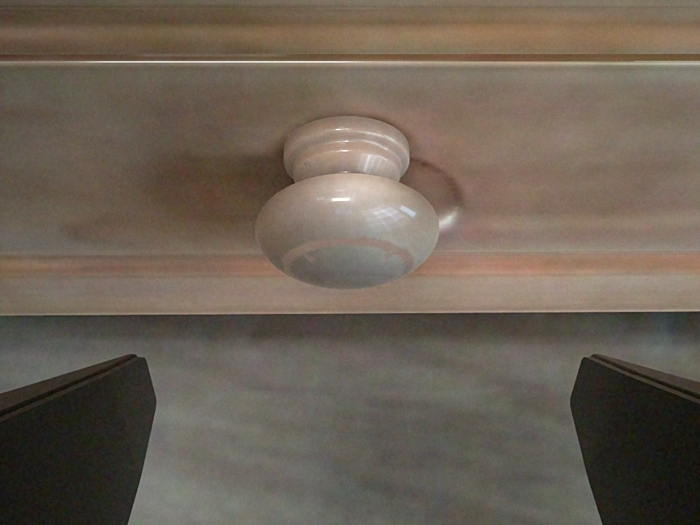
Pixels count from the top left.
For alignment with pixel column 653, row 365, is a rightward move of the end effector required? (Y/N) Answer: Y
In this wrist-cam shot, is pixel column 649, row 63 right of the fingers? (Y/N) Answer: Y
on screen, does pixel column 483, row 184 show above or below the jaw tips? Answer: above
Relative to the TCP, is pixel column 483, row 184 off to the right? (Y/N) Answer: Y
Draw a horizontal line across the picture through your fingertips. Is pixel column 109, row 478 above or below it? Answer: below
